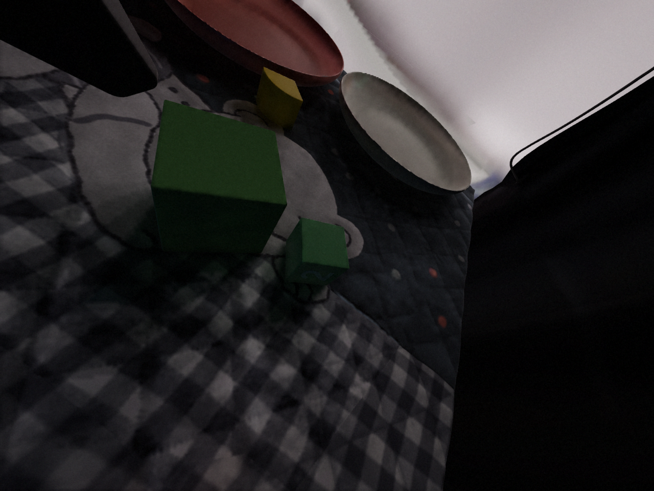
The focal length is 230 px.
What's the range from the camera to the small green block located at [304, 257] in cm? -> 11.9
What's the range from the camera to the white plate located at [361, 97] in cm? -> 30.5
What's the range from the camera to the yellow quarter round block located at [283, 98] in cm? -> 19.1
